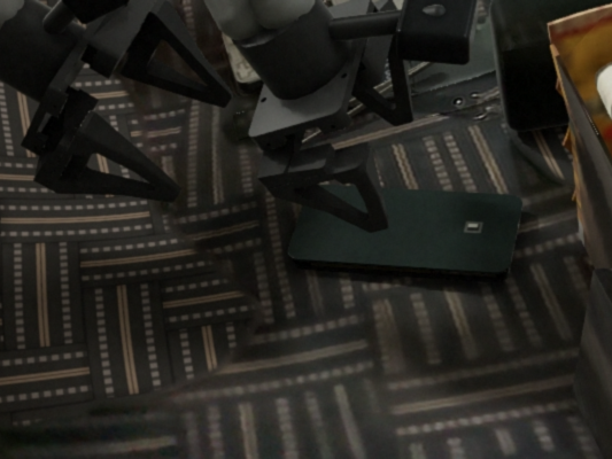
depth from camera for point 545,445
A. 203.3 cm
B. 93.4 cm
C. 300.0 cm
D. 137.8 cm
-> B
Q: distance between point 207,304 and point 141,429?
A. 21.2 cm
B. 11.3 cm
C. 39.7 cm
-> B
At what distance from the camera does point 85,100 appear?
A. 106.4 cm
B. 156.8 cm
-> A
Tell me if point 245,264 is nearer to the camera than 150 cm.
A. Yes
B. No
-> A
